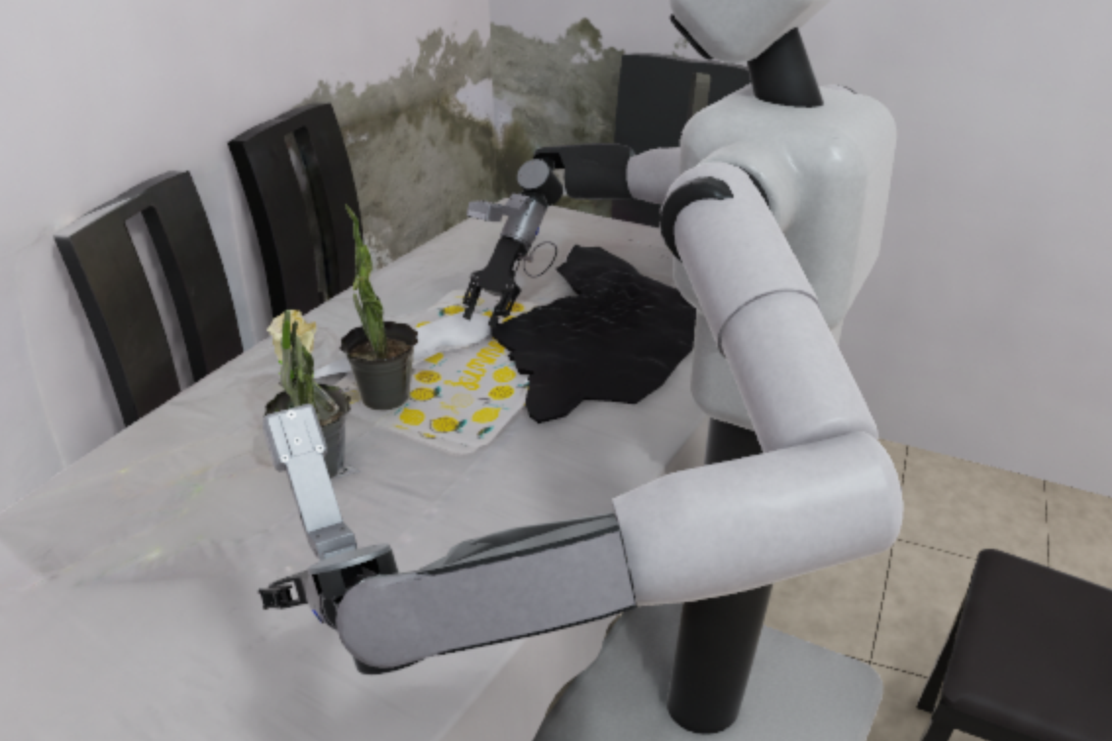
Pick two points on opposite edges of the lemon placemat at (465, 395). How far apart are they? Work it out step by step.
Actual size ≈ 24.5 cm
Edges: (379, 419), (527, 378)
Size in the image = √((527 - 379)² + (419 - 378)²) = 154 px
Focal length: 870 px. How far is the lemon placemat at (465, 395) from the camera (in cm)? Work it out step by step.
Depth = focal length · actual size / size in the image = 870 · 24.5 / 154 = 138.4 cm
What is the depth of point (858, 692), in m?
1.418
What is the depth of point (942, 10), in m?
1.764
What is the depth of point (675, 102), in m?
2.050
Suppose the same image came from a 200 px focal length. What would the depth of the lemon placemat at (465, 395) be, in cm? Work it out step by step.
Depth = focal length · actual size / size in the image = 200 · 24.5 / 154 = 31.8 cm
